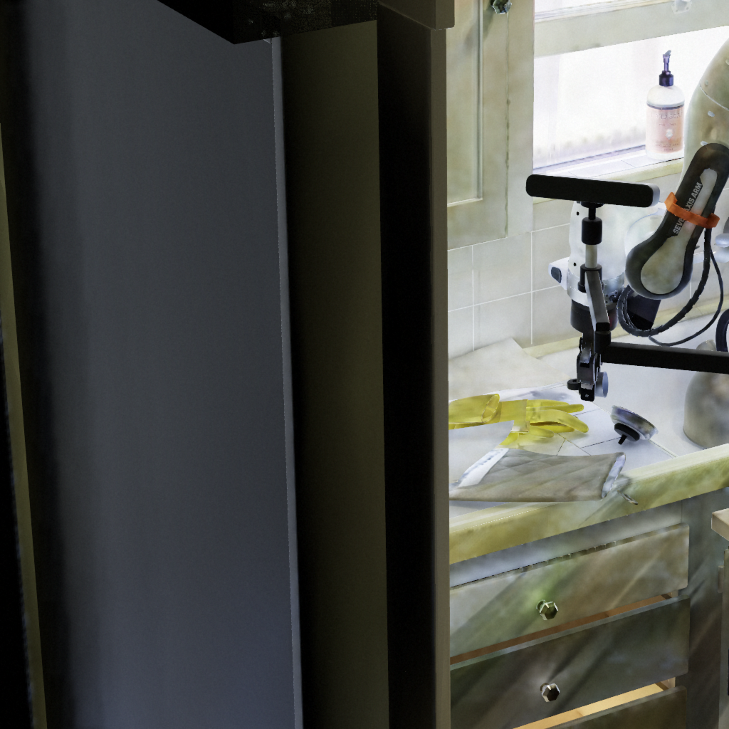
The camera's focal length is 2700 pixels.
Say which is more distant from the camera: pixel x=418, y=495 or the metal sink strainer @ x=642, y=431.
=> the metal sink strainer @ x=642, y=431
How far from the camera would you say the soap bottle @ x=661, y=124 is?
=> about 4.64 metres
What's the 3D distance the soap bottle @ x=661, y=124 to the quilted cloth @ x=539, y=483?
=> about 0.86 metres
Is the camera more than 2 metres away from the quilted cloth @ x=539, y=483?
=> yes
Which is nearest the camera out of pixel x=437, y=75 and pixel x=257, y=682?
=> pixel x=437, y=75
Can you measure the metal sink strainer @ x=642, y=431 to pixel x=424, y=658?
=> about 1.60 metres
